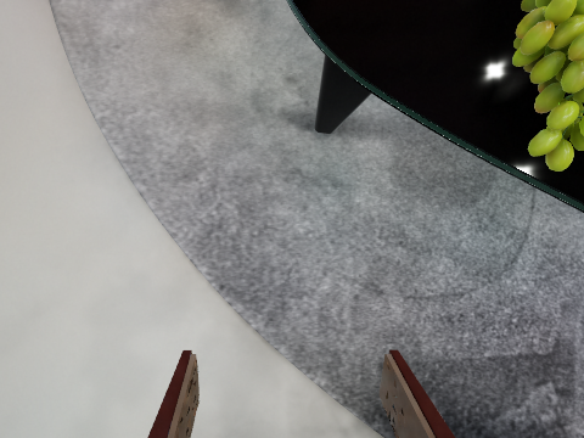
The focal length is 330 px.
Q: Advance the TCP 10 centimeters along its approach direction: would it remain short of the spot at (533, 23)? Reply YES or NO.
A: YES
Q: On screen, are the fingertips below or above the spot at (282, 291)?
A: Below
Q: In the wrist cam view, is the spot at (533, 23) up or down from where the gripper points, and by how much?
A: Up by 18.3 centimeters
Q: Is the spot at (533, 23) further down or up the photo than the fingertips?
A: Up
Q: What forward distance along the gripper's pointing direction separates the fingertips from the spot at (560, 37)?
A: 23.0 centimeters
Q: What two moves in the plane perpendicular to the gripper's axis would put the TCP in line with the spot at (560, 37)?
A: Right by 26.3 centimeters and up by 16.7 centimeters
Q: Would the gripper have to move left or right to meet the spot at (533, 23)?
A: Right
